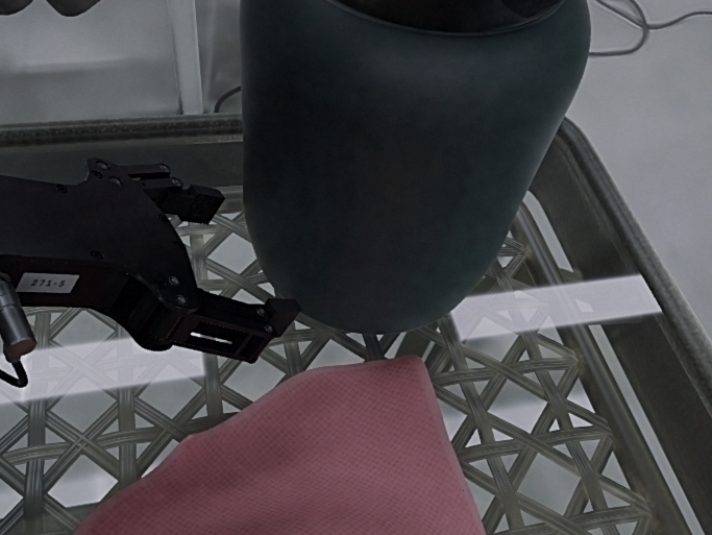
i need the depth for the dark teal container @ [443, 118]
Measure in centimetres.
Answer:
22.6 cm or so.
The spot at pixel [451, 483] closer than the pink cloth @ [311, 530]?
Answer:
no
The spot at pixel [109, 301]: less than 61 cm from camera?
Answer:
yes
